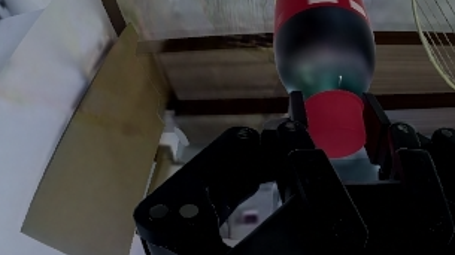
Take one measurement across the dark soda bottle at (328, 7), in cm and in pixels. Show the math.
Physical size ~ 5.5 cm
Edge pixels: (274, 11), (363, 6)
Size in the image = sqrt((363 - 274)**2 + (11 - 6)**2) = 89 px
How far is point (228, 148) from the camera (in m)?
0.109
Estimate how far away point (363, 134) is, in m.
0.144
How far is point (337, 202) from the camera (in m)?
0.079
